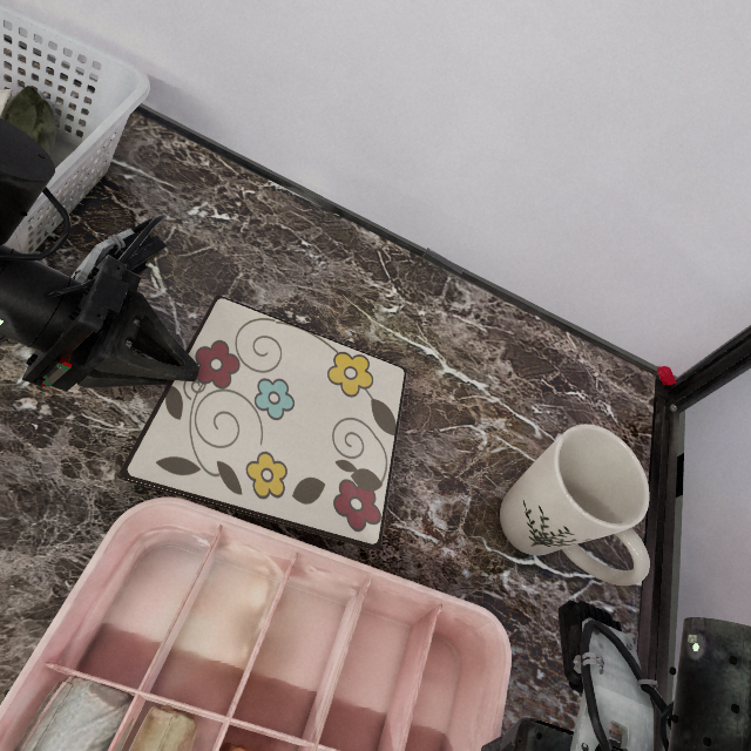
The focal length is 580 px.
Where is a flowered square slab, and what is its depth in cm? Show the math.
Location: (309, 404)
Edge pixels: (165, 386), (395, 450)
Apparent size = √((395 − 165)² + (450 − 386)²) = 239 px
Physical size ≈ 20.4 cm
Depth = focal length × physical size ÷ apparent size = 580 × 20.4 ÷ 239 = 49.5 cm
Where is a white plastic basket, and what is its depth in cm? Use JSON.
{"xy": [114, 76], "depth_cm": 58.1}
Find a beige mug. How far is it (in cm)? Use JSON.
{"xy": [562, 513], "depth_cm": 49.0}
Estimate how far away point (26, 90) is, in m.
0.571
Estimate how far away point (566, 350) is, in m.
0.756
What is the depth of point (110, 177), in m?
0.630
